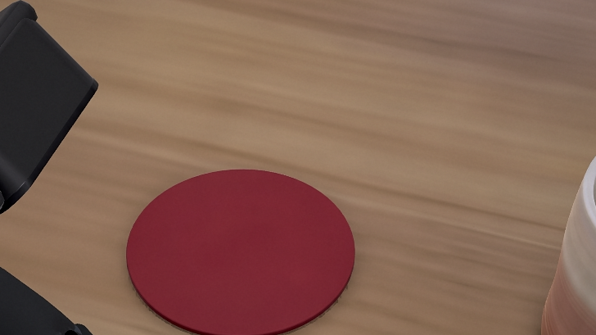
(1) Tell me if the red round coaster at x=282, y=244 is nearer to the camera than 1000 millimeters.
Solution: yes
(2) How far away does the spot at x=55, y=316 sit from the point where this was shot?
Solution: The spot at x=55, y=316 sits about 456 millimeters away.
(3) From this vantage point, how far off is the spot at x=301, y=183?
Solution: Estimated at 700 millimeters.
